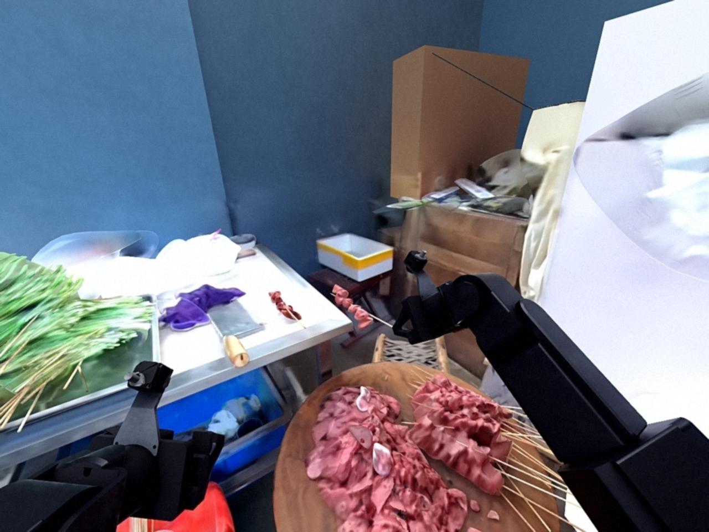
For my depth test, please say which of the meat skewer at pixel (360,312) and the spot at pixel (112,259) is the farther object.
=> The spot at pixel (112,259)
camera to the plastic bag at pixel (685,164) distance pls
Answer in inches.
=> Around 20.5 in
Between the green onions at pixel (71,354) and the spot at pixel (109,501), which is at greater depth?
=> The green onions at pixel (71,354)
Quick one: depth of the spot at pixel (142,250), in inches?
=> Around 39.4 in
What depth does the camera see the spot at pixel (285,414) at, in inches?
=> Around 31.0 in
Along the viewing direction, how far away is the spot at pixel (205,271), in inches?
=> Around 37.0 in
